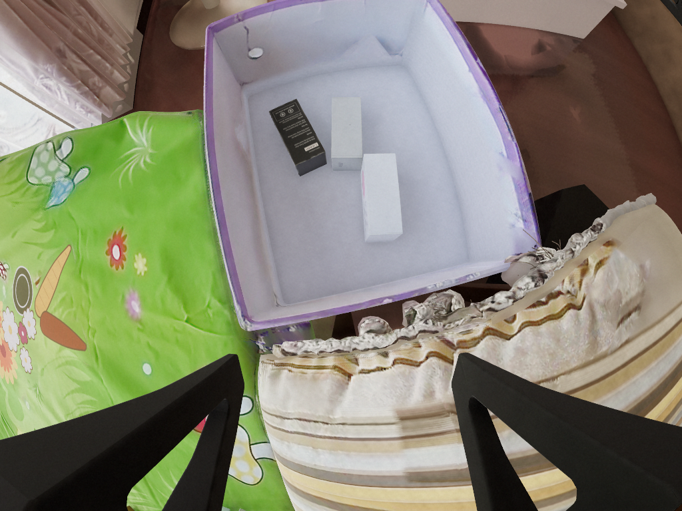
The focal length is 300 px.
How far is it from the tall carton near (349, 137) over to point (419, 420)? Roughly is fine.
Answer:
Around 29 cm
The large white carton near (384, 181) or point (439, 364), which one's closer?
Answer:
Point (439, 364)
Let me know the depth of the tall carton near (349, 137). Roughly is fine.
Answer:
Around 32 cm
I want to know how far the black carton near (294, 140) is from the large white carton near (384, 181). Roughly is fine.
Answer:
Around 12 cm
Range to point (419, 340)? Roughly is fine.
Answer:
Around 17 cm
